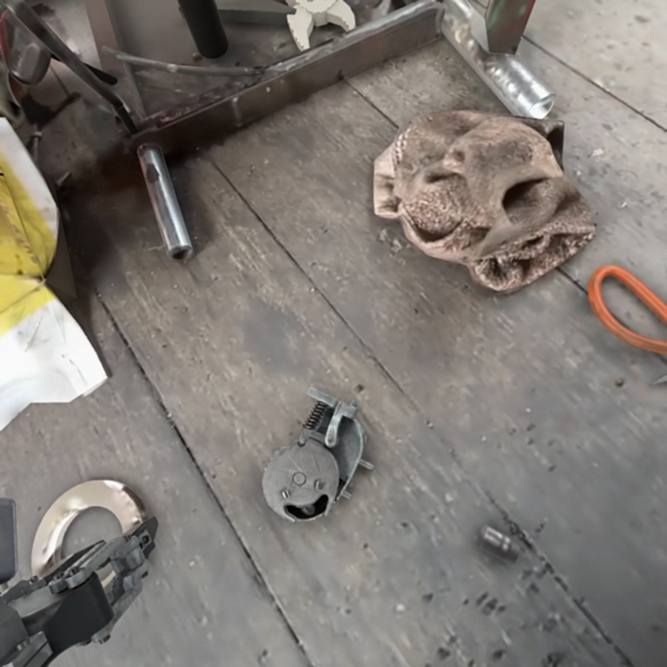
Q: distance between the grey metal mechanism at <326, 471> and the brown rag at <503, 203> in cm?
26.0
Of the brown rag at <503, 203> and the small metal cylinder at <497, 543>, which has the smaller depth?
small metal cylinder
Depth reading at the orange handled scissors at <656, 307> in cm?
33.5
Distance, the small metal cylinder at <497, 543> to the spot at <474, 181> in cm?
28.2
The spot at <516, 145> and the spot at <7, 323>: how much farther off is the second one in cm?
6.7
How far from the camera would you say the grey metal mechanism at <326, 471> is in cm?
29.8
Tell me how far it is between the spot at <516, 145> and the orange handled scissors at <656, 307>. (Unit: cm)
17.9
